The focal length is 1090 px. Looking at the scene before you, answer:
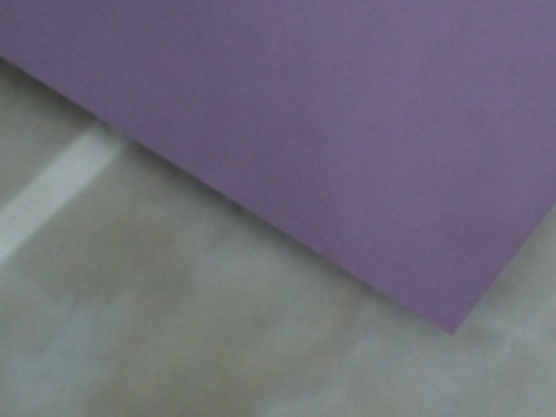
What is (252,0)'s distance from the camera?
143 millimetres

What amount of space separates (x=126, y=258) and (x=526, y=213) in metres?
0.059

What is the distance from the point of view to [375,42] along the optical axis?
0.147 metres

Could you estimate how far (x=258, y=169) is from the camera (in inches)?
5.93

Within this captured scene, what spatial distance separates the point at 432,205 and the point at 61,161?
53 mm

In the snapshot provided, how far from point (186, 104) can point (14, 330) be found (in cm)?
4.4

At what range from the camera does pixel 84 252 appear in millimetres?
159

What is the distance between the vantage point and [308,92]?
0.148 meters

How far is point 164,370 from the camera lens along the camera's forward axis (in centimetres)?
16.6

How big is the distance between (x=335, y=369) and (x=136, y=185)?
4.2 centimetres

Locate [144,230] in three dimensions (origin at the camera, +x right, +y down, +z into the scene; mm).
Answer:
(-19, 3, 159)

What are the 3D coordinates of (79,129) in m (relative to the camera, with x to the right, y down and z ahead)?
(-0.028, -0.011, 0.154)

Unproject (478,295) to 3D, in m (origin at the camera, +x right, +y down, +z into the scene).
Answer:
(0.030, 0.013, 0.161)

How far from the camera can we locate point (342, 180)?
15.3 cm

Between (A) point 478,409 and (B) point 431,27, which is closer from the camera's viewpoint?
(B) point 431,27

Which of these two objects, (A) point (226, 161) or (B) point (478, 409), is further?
(B) point (478, 409)

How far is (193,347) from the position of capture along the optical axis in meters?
0.165

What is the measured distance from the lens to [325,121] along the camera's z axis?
0.150 metres

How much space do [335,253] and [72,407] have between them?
4.7cm
